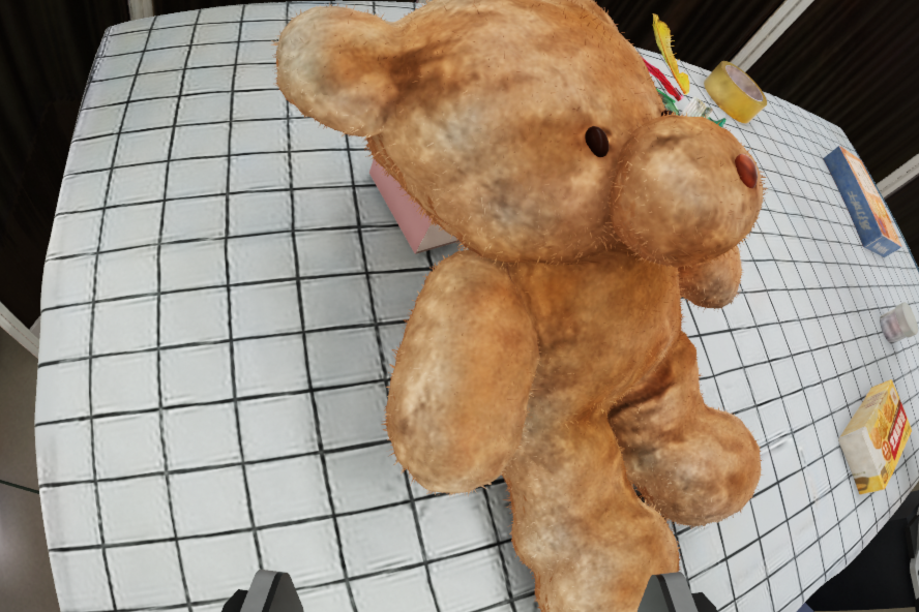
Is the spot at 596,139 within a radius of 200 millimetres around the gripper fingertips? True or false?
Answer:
true
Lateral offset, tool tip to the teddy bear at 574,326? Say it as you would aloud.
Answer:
forty-five millimetres right
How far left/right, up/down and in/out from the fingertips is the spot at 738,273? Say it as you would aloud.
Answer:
one hundred sixty-eight millimetres right, twenty-one millimetres up, two hundred one millimetres forward
